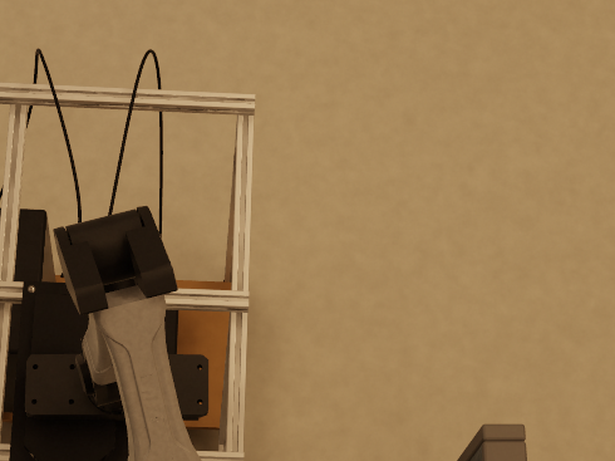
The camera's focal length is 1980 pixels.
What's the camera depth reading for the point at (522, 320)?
2.97 m

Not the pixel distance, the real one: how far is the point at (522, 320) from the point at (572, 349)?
0.09 m

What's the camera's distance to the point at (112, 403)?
2.13 m

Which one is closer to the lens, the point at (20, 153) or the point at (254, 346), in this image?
The point at (20, 153)

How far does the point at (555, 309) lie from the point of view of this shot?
2.98 m

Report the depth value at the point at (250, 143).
2.36 m

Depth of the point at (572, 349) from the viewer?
2.96 m

